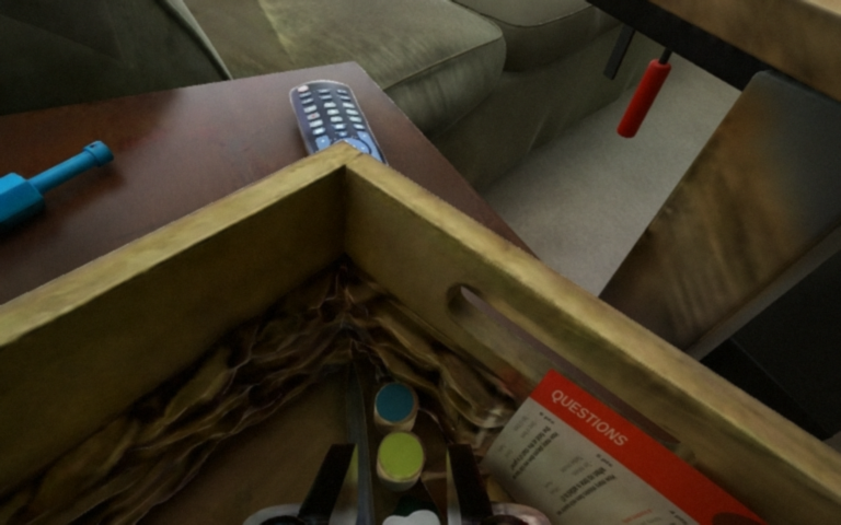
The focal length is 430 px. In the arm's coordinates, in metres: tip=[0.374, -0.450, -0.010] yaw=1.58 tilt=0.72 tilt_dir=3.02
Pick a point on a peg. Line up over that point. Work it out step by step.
Peg: at (395, 448)
Spot straight below the gripper: (390, 515)
Gap right in the image ≈ 0.000 m
Gap up in the image ≈ 0.019 m
Image right, in the arm's axes = (cos(yaw), sin(yaw)) = (cos(1.58), sin(1.58)) = (-0.009, 1.000)
Image up, in the arm's axes = (-sin(yaw), cos(yaw)) = (-1.000, -0.009)
Move = gap right × image right + gap up × image up = 0.000 × (-0.009, 1.000) + 0.019 × (-1.000, -0.009) = (-0.019, 0.000) m
Goal = tip + move = (0.374, -0.450) + (-0.019, 0.000) = (0.355, -0.450) m
Distance to move = √((-0.019)² + 0.000²) = 0.019 m
Already lined up (within 0.02 m)? 0.019 < 0.02, so yes
